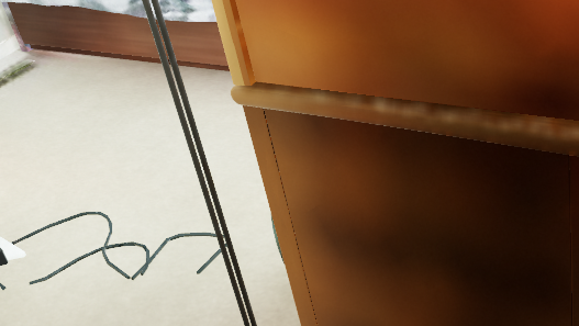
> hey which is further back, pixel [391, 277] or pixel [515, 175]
pixel [391, 277]
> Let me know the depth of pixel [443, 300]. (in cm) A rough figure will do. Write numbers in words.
eighty-five centimetres
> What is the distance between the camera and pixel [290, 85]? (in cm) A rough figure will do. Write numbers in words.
eighty-one centimetres
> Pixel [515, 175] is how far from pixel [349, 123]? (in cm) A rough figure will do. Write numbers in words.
seventeen centimetres
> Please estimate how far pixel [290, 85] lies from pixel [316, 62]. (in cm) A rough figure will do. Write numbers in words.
five centimetres
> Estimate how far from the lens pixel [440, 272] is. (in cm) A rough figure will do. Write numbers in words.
eighty-three centimetres
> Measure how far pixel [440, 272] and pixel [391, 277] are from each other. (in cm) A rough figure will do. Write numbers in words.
six centimetres
